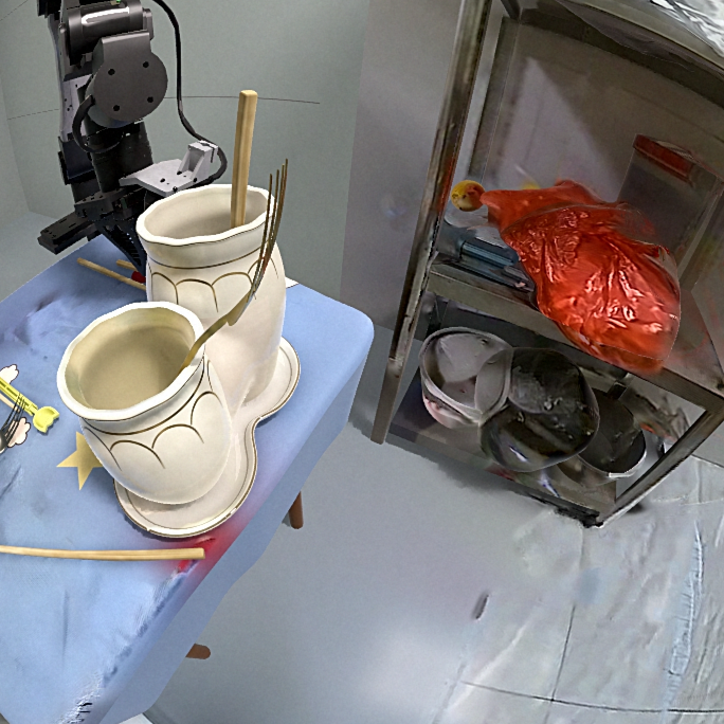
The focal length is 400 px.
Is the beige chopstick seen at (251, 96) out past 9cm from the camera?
yep
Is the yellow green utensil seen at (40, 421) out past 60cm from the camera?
nope
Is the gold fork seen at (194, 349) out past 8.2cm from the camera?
yep
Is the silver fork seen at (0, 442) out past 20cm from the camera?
yep
